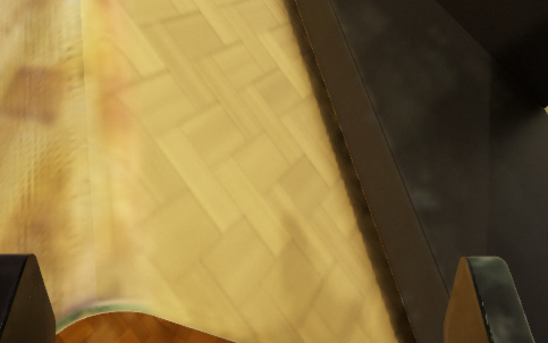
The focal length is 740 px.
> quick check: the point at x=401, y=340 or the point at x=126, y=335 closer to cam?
The point at x=401, y=340
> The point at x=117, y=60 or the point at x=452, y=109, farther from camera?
The point at x=452, y=109
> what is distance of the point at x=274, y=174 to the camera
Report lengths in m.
0.249 m
